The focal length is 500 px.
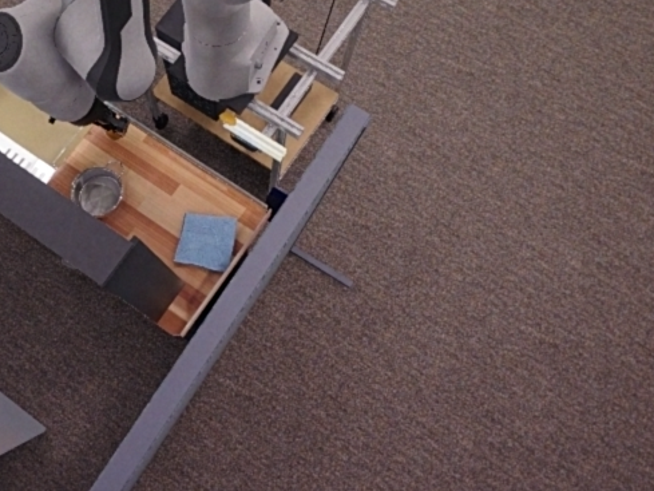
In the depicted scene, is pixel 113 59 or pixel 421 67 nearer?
pixel 113 59

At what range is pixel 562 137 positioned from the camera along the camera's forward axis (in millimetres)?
1715

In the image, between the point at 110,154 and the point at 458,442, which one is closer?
the point at 110,154

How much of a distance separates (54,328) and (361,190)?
3.258 ft

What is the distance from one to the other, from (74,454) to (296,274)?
2.624 feet

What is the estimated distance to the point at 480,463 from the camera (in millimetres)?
1409

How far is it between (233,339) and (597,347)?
0.993 m

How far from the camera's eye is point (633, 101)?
5.850 ft

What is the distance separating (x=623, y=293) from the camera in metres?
1.605

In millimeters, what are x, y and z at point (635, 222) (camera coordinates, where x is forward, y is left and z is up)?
(1671, -844, 53)

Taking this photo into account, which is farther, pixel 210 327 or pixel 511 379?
pixel 511 379

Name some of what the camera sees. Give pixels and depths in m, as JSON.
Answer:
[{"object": "blue cloth", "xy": [205, 238], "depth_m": 0.905}, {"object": "steel pot", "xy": [102, 189], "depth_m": 0.908}]

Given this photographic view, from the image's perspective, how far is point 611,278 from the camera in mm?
1612

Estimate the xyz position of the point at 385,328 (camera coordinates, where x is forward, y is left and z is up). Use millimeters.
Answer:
(1467, -148, -238)

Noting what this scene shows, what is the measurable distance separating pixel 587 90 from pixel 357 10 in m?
0.952

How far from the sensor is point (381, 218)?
1555 mm

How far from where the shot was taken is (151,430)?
1.926 feet

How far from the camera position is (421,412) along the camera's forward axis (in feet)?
4.657
